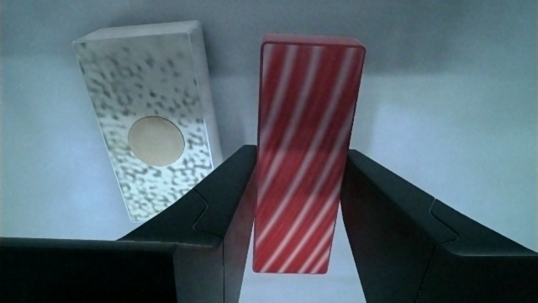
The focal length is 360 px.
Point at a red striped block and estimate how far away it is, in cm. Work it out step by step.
Position in the image: (289, 175)
Edges: (256, 152), (347, 156)
Span in the image = √((347 − 256)² + (156 − 152)²) = 91 px
Actual span ≈ 2.5 cm
Distance = focal length × actual span / span in the image = 360 × 2.5 / 91 = 9.9 cm
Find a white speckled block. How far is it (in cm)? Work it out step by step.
Position in the image: (157, 129)
Edges: (101, 132), (212, 95)
Span in the image = √((212 − 101)² + (132 − 95)²) = 117 px
Actual span ≈ 4.0 cm
Distance = focal length × actual span / span in the image = 360 × 4.0 / 117 = 12.3 cm
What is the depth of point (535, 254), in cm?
5.6
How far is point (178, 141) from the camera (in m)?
0.125
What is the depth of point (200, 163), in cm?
13.0
